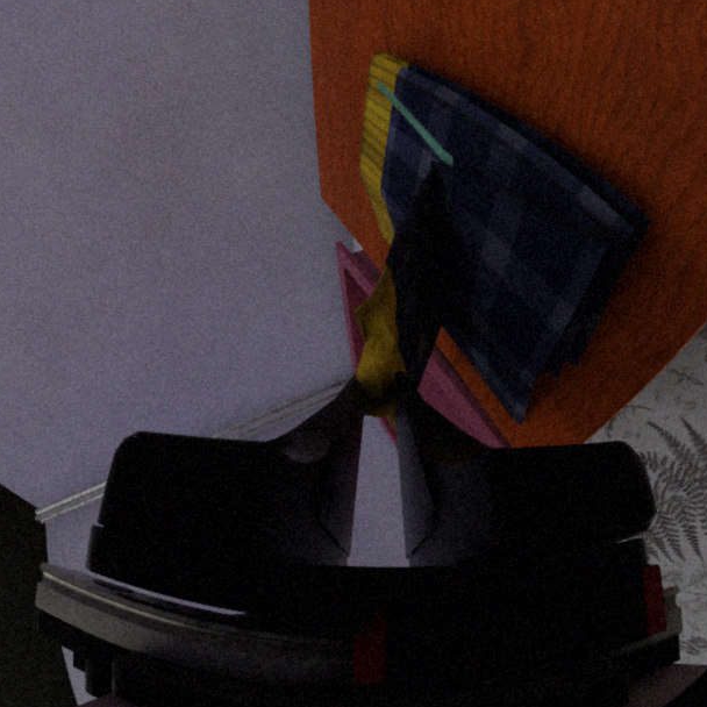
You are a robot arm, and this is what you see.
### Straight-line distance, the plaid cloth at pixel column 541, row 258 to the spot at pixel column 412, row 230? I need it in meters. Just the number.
0.051

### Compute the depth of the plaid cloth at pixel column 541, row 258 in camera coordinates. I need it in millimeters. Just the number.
109

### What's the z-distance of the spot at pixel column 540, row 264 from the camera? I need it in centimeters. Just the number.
11.0

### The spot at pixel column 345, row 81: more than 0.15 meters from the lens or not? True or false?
true

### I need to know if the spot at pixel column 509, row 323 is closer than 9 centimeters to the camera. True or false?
false

